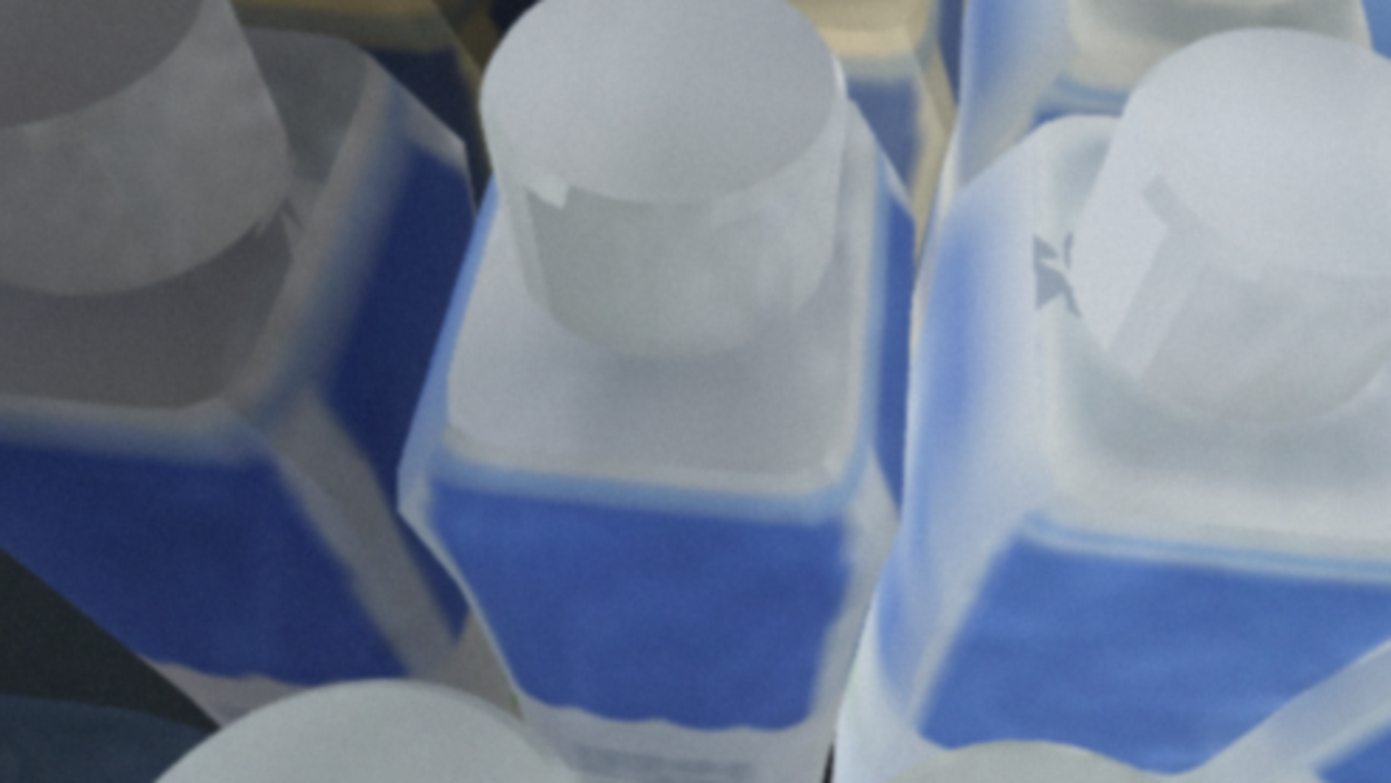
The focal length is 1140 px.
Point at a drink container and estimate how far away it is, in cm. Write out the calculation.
Location: (654, 477)
Edges: (436, 347), (906, 450)
Size in pixels = √((906 - 436)² + (450 - 347)²) = 481 px
Physical size ≈ 4.3 cm
Depth = focal length × physical size / size in pixels = 1140 × 4.3 / 481 = 10.2 cm
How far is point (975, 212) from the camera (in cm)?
11.9
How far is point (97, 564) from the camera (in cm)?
11.6
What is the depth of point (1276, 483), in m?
0.093
